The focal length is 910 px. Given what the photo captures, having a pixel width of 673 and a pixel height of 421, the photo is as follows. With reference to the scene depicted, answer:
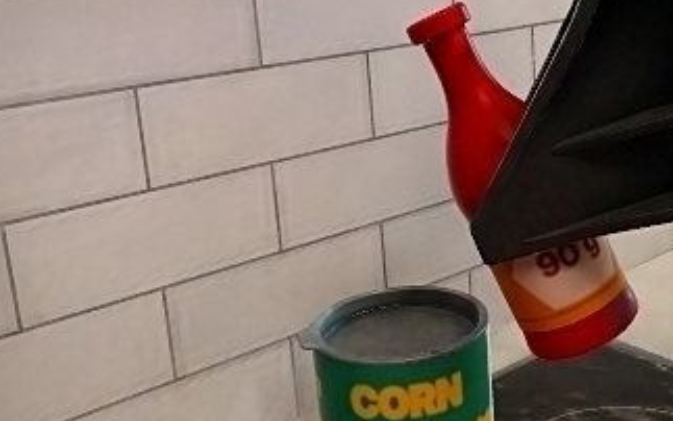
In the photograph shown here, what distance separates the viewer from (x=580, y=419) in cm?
34.8

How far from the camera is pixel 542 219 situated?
22.9 centimetres

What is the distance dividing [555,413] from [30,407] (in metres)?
0.188

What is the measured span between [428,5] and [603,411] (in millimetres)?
181

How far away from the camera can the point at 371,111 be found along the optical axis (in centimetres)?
37.5

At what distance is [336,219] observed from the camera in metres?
0.376

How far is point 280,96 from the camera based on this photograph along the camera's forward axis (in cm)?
35.1

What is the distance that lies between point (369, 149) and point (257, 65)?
6.3cm

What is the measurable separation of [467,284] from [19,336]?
0.644 ft

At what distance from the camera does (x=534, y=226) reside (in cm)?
23.0

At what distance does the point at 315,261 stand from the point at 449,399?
0.096 meters

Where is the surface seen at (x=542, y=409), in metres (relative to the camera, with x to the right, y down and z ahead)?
(0.082, 0.079, 0.359)

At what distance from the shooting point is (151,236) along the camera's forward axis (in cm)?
33.4

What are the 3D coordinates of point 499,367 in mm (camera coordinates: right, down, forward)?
(73, 70, 405)

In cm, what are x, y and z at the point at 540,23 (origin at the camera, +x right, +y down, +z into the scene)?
(9.7, -8.9, 42.0)

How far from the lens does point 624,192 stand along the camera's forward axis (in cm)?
22.0

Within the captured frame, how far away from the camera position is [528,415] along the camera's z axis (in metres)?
0.356

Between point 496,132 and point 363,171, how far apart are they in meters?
0.148
